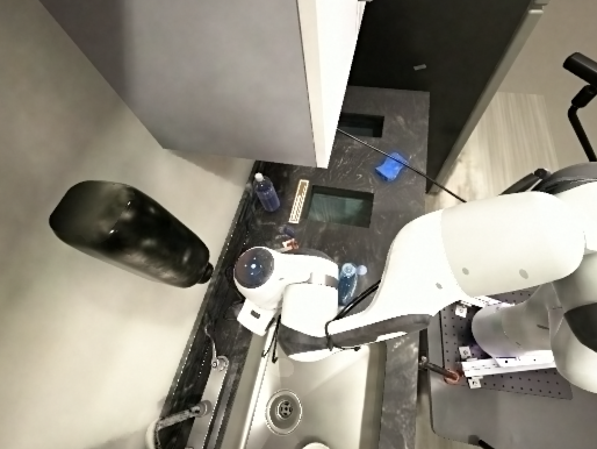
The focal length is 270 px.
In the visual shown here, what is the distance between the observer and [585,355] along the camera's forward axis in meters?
0.414

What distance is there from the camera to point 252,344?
85.4 centimetres

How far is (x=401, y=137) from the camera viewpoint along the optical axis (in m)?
1.077

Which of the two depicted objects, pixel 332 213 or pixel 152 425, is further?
pixel 332 213

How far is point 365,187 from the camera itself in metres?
0.996

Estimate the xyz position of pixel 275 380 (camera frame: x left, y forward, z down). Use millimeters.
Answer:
(67, 894, 508)

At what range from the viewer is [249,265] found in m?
0.443

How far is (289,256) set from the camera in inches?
18.40

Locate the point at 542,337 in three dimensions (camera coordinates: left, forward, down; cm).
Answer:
(-54.2, 55.8, 25.1)

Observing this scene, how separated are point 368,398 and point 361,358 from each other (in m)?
0.110

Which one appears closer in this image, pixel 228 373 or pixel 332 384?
pixel 228 373

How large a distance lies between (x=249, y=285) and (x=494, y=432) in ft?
2.777

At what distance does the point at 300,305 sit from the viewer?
43.6 centimetres

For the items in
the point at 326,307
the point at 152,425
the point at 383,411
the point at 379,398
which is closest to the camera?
the point at 326,307

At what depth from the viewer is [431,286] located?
0.972 feet

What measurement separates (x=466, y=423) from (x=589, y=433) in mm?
328

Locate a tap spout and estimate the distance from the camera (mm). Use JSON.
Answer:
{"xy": [152, 439], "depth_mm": 498}

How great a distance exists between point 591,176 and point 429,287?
21.3 cm
